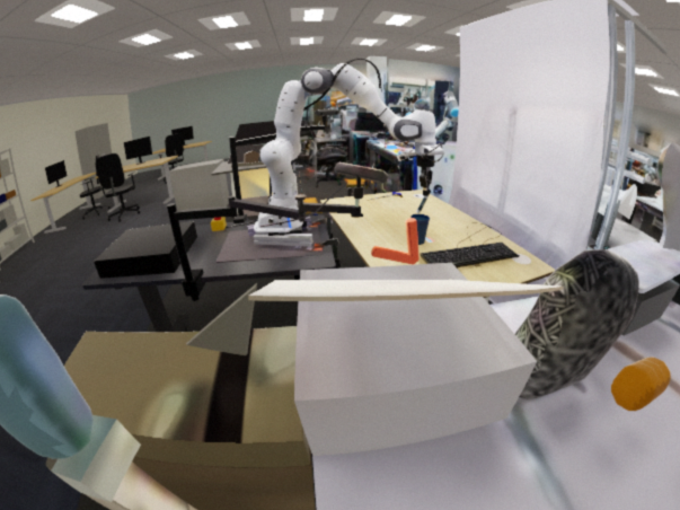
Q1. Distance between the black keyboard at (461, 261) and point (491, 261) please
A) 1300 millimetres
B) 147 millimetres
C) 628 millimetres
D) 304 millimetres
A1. B

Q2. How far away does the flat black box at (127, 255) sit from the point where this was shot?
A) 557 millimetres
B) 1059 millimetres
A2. B

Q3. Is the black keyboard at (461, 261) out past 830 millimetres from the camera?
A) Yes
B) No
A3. A

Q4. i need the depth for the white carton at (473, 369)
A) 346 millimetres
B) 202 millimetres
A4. A

